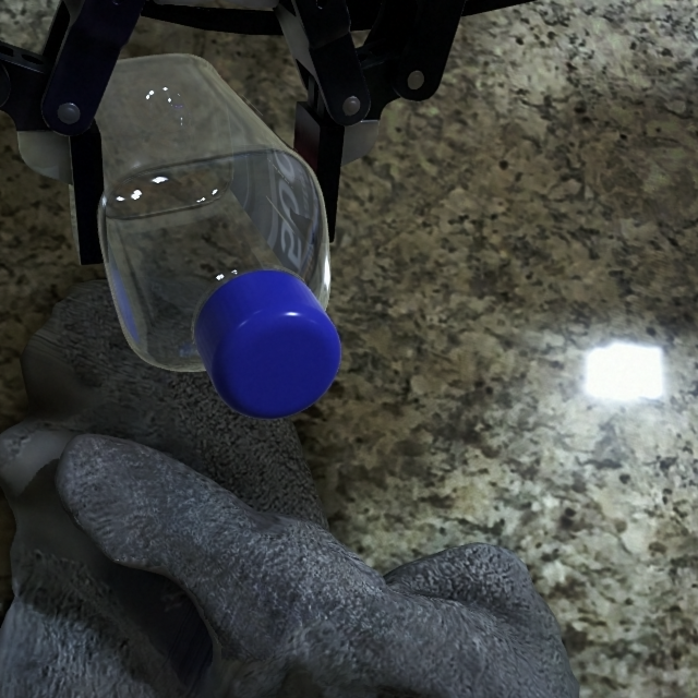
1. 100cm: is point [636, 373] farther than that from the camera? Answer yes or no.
No.
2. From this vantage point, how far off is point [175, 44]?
Approx. 43.1cm.
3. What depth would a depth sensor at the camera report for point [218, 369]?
Approx. 17.8cm.
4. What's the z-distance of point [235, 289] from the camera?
Approx. 18.4cm.
